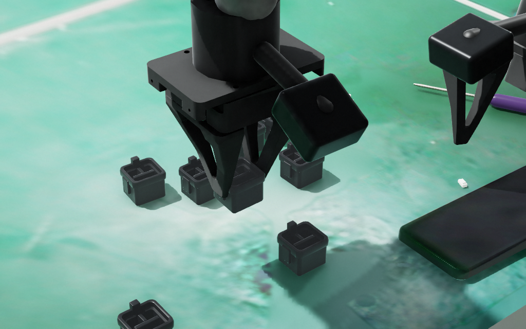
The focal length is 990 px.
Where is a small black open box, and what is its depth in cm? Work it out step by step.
Location: (148, 173)
Endpoints: (135, 155), (151, 201)
Apparent size = sqrt((151 - 135)^2 + (201 - 155)^2) = 49 px
Real size: about 3.9 cm
Distance = focal length * real size / apparent size = 990 * 3.9 / 49 = 78.8 cm
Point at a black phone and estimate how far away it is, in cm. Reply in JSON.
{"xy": [456, 230], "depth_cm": 75.9}
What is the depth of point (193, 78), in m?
0.630
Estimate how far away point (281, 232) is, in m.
0.735
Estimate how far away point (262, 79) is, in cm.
62.9
